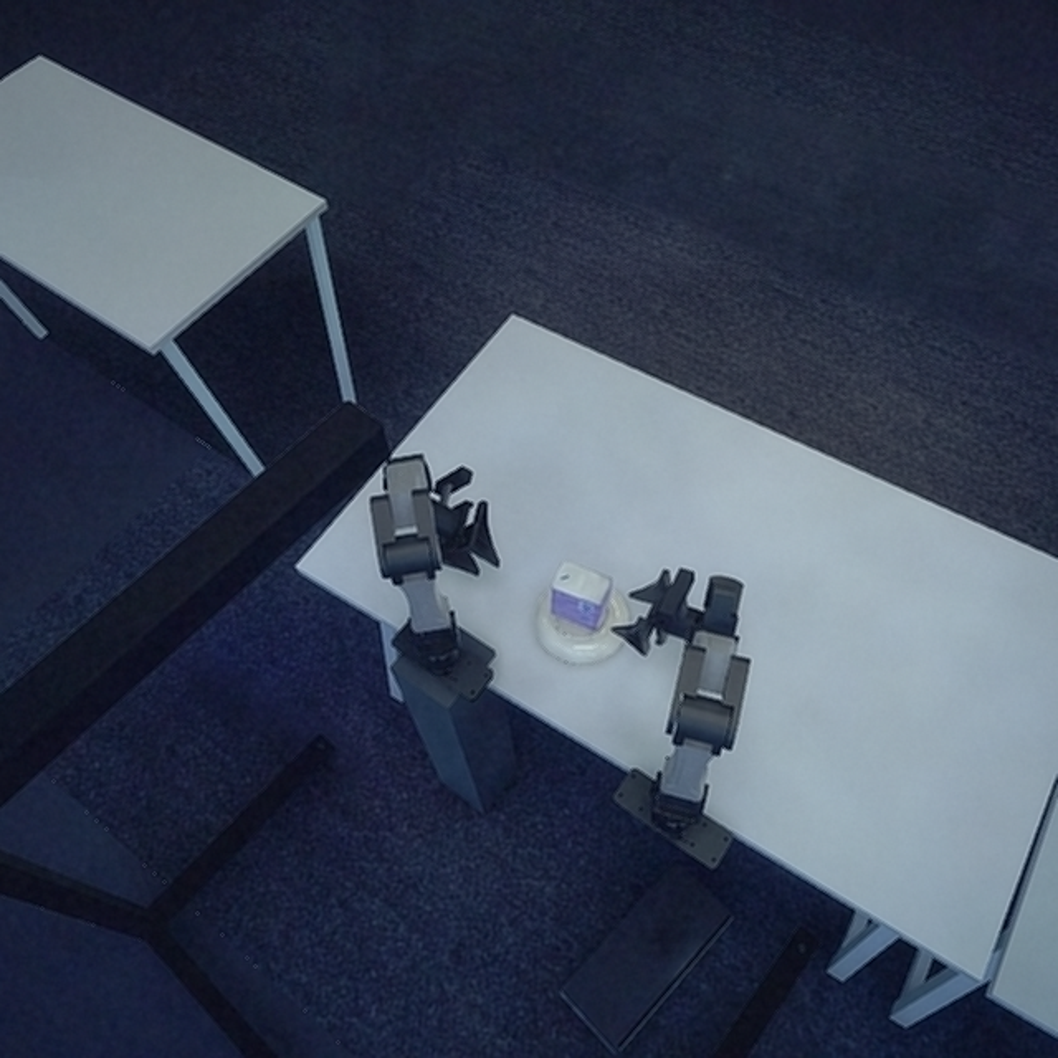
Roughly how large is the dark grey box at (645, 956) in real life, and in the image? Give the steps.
Actual size ≈ 38.1 cm
Edges: (586, 1023), (707, 889)
Size in the image = sqrt((707 - 586)^2 + (1023 - 889)^2) = 181 px
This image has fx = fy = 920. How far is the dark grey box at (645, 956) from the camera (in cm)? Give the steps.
Depth = focal length * actual size / size in the image = 920 * 38.1 / 181 = 193.7 cm
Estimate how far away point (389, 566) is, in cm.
137.4
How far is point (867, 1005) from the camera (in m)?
2.079
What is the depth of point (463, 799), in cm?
235.7
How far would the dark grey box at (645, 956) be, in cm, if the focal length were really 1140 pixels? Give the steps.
Depth = focal length * actual size / size in the image = 1140 * 38.1 / 181 = 240.0 cm
